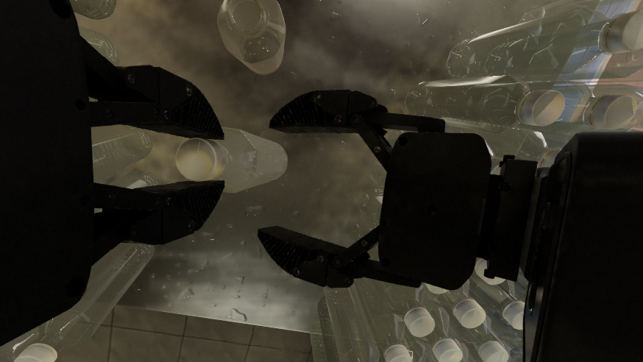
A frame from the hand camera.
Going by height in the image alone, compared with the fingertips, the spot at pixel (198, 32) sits higher.
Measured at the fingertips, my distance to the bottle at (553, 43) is 33 cm.
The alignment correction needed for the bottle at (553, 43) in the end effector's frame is 30 cm right and 11 cm up.
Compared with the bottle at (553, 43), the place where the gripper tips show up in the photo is lower.
